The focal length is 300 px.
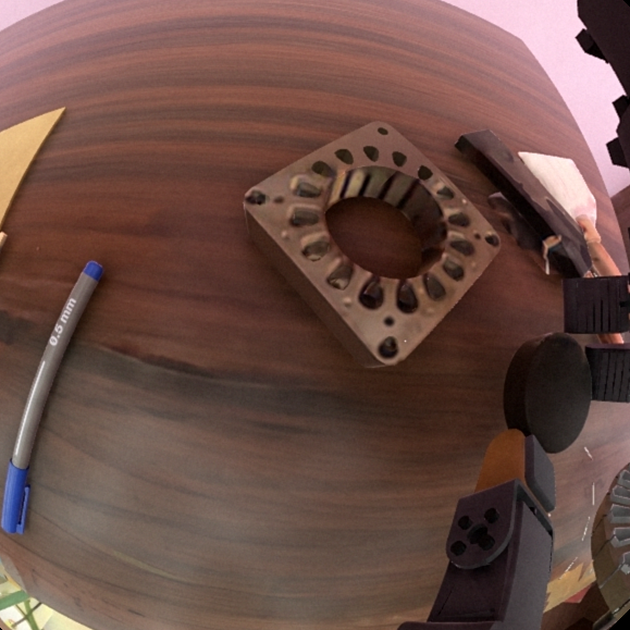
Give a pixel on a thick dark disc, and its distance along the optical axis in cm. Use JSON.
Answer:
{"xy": [557, 371], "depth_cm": 8.7}

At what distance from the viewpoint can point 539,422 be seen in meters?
0.082

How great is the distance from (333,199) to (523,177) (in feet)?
0.384

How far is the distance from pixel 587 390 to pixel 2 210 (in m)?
0.300

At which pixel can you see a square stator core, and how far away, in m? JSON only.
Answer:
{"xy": [429, 202], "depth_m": 0.109}

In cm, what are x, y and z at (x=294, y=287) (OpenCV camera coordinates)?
(-0.8, -1.0, 11.2)

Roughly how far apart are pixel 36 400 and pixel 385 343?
0.138 metres

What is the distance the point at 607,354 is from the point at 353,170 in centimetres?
12.8

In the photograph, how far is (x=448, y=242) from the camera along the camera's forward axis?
102mm

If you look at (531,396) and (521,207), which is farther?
(521,207)

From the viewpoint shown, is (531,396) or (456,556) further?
(531,396)

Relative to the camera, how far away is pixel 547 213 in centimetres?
12.9

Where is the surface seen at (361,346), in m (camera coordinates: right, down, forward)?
(0.015, 0.010, 0.094)

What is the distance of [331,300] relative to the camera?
91 millimetres

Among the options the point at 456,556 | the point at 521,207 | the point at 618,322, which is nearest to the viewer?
the point at 456,556

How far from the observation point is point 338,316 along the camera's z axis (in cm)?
9.2

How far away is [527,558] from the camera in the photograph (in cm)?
4.5

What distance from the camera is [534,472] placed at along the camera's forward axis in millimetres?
65

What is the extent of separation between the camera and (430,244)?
0.116 meters
